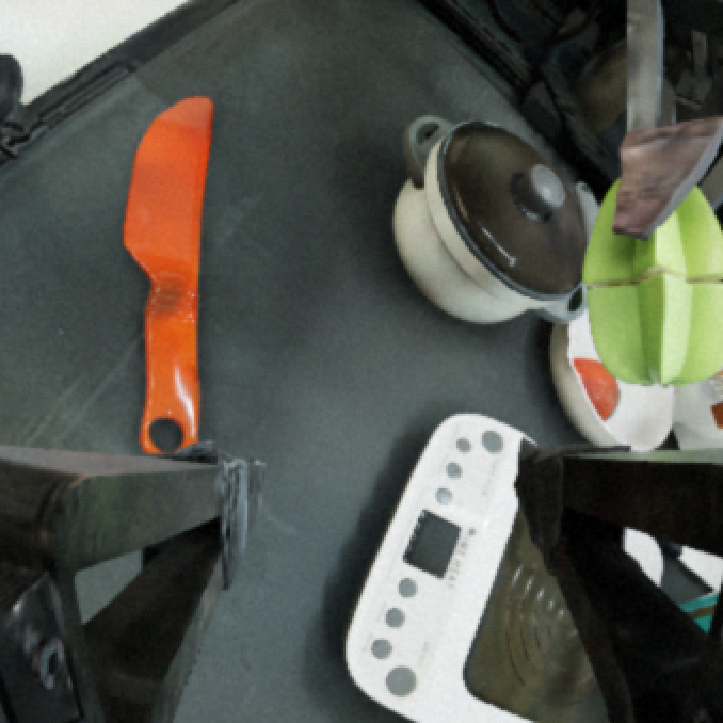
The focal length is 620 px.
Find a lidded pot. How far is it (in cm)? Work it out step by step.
Pixel: (502, 167)
Edge pixels: (450, 131), (576, 290)
Span in pixels = √((576 - 450)² + (290 - 131)²) = 203 px
Actual span ≈ 11.3 cm
Depth = focal length × actual span / span in pixels = 620 × 11.3 / 203 = 34.5 cm
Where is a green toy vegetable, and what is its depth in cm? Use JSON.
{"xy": [653, 318], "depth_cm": 16.9}
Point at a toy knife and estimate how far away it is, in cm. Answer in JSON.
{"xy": [180, 173], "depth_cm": 29.3}
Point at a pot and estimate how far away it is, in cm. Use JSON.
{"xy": [427, 214], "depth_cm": 32.6}
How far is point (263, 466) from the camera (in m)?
0.116
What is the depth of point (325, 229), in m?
0.335
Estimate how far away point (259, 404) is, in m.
0.271
